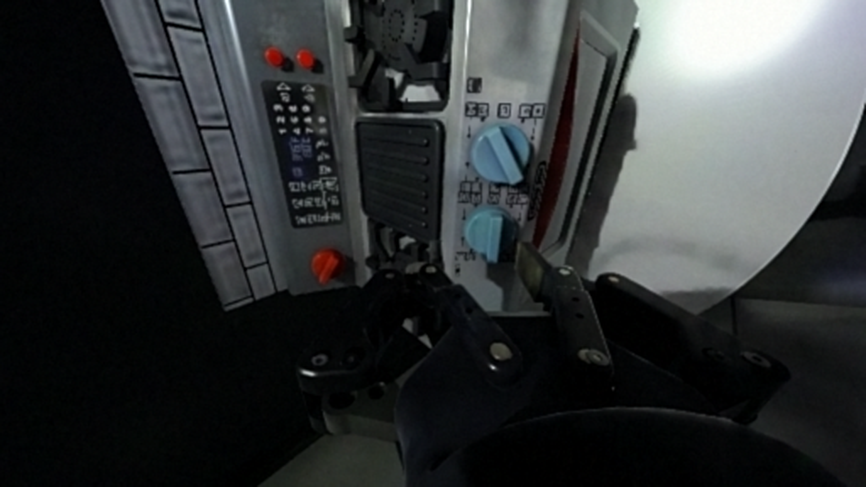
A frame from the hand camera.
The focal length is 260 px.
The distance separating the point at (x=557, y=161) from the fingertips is 5.2 inches.
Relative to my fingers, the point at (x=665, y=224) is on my right.
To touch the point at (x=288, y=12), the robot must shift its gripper 6.4 inches left, 6.7 inches up and 6.3 inches forward.
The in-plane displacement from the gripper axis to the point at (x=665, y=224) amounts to 13.2 inches right and 2.5 inches down.
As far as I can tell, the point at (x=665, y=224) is 15.8 inches from the camera.
